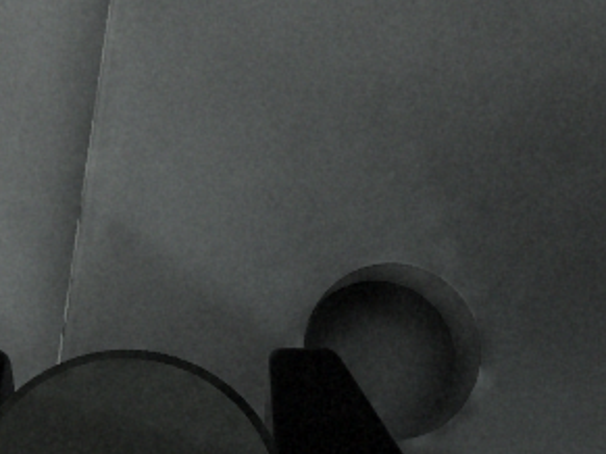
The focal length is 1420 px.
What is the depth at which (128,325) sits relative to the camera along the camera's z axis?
13.5cm

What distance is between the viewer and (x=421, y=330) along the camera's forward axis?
151mm

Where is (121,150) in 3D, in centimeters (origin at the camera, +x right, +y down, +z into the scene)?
(-1.8, -0.7, 13.8)

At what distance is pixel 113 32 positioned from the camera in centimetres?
13.9

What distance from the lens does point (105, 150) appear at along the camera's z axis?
0.138m

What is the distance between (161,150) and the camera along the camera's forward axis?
13.8cm

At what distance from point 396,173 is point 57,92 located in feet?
0.128

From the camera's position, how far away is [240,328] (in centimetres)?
13.6

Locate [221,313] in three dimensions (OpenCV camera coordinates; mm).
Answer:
(-8, 8, 136)

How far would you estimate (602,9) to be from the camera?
0.469 ft

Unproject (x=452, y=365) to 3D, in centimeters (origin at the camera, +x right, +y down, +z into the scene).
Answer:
(1.6, 1.5, 15.0)

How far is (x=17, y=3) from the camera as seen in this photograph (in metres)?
0.153

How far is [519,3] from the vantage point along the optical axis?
14.3cm

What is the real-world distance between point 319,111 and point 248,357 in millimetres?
25
